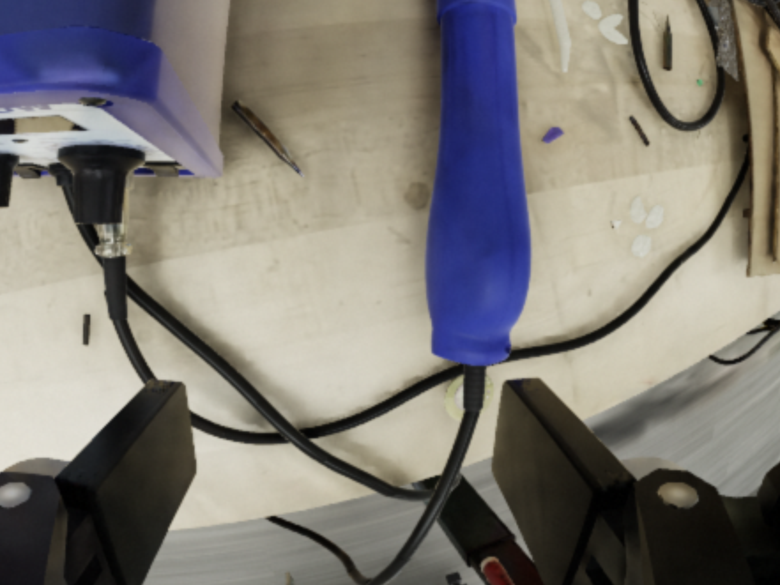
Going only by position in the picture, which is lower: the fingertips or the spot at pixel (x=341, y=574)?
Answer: the spot at pixel (x=341, y=574)
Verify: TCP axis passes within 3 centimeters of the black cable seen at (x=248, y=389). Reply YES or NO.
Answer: NO
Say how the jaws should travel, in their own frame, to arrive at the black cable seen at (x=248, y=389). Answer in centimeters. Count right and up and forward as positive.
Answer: (-4.1, -3.7, 9.5)
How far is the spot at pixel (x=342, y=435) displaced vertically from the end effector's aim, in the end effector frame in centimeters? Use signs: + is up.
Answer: -6.9
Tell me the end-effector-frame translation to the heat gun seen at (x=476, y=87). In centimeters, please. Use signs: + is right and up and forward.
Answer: (5.2, 8.7, 9.2)
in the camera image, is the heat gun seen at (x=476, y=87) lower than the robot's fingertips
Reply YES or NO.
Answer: NO
